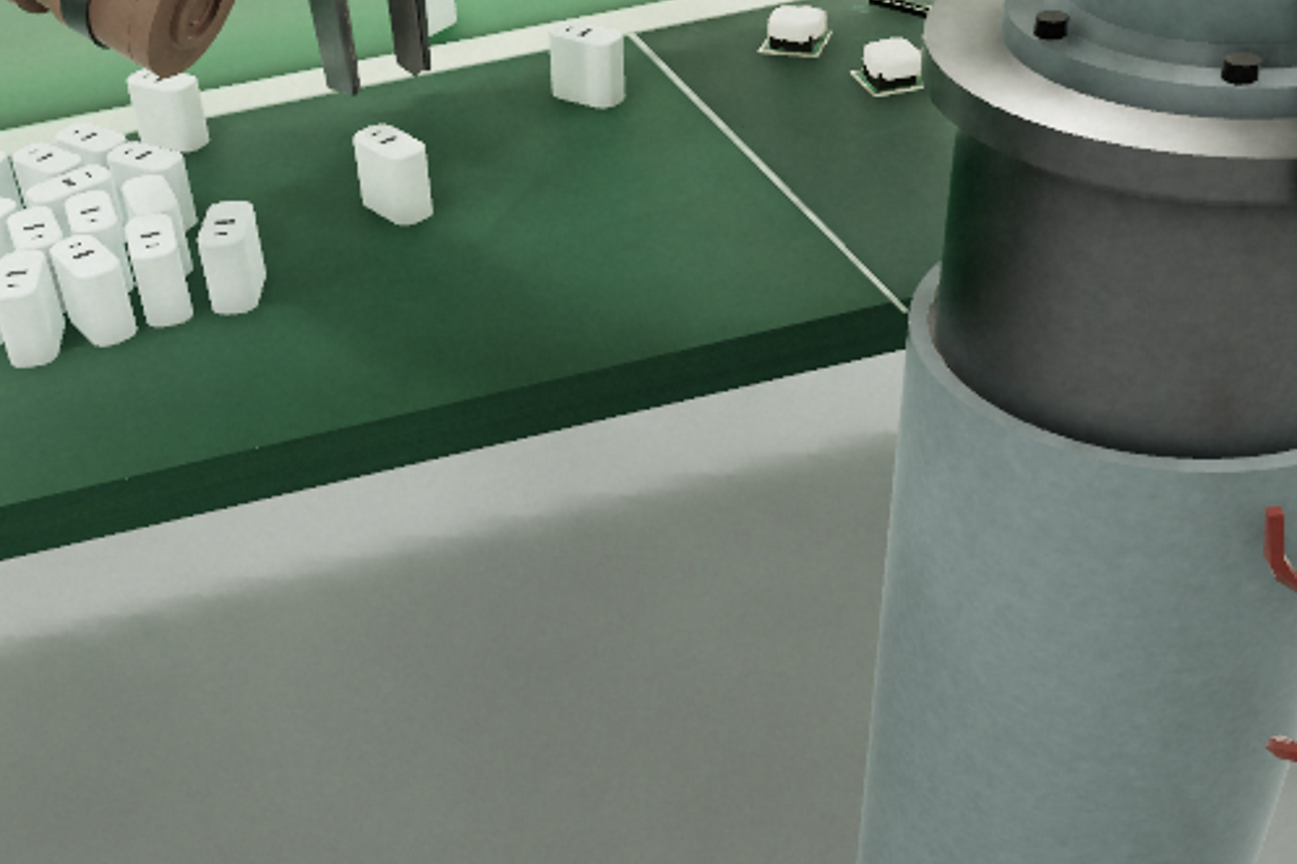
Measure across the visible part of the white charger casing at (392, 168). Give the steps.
Physical size ≈ 5.6 cm
Endpoints: (387, 125), (399, 223)
Size in the image = sqrt((399 - 387)^2 + (223 - 125)^2) = 99 px
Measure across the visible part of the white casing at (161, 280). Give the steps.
Physical size ≈ 5.8 cm
Endpoints: (145, 217), (172, 323)
Size in the image = sqrt((172 - 145)^2 + (323 - 217)^2) = 109 px
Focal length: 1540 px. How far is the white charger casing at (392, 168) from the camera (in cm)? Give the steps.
Depth = focal length * physical size / size in the image = 1540 * 5.6 / 99 = 87.1 cm
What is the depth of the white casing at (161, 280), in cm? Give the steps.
Depth = focal length * physical size / size in the image = 1540 * 5.8 / 109 = 81.9 cm
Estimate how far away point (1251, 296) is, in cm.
48.1
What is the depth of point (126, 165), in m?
0.864
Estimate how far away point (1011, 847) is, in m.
0.651
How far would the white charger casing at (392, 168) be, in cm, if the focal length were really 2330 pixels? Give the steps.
Depth = focal length * physical size / size in the image = 2330 * 5.6 / 99 = 131.8 cm
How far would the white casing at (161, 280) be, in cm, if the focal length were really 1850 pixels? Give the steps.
Depth = focal length * physical size / size in the image = 1850 * 5.8 / 109 = 98.4 cm
